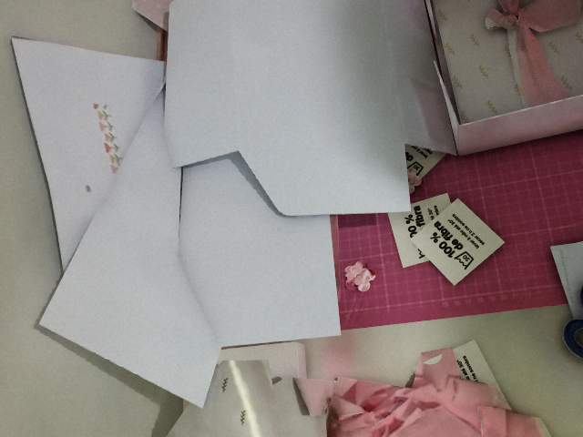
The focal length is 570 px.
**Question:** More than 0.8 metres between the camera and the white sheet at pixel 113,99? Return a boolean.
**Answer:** false

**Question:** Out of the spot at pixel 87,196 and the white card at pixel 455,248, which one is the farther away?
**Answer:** the white card at pixel 455,248

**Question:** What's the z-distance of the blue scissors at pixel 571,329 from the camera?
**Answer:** ~0.465 metres

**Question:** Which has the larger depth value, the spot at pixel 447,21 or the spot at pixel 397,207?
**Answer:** the spot at pixel 447,21

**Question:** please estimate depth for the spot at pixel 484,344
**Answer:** ~0.500 metres

